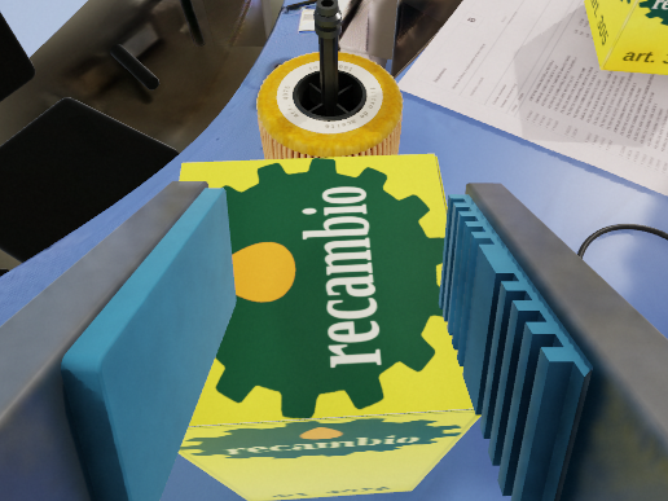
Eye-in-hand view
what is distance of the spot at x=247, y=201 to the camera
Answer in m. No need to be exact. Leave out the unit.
0.14

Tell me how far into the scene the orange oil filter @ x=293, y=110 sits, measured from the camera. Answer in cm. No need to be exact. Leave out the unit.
22

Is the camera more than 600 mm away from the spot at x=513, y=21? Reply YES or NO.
NO.

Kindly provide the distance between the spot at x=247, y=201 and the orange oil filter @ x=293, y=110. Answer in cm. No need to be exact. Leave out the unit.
10

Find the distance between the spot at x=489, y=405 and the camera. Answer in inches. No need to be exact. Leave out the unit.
2

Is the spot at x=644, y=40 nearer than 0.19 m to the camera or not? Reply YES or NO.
NO.

